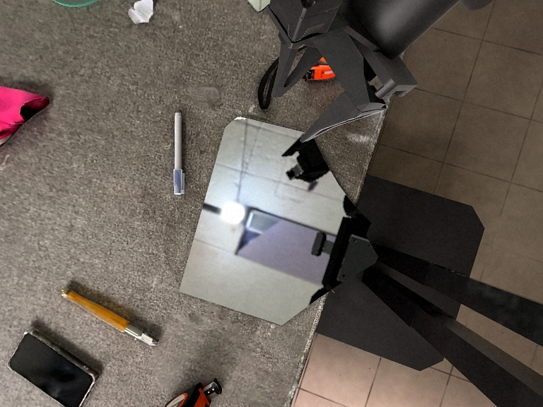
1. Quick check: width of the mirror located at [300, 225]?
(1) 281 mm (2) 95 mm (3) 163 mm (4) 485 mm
1
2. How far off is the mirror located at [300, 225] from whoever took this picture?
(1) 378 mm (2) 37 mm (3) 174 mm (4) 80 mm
1
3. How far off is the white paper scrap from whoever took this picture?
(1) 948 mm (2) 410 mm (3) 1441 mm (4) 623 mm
2
